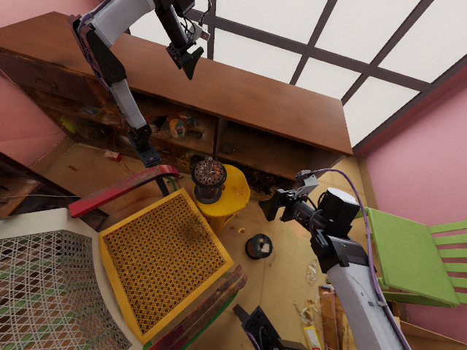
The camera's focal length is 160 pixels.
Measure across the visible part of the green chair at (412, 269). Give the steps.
Real span: about 49.9 cm
Edge pixels: (409, 303), (418, 223)
Span in the image = sqrt((418 - 409)^2 + (303 - 223)^2) = 81 px
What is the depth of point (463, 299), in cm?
81.0
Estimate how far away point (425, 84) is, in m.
1.173
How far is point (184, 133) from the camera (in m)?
1.116
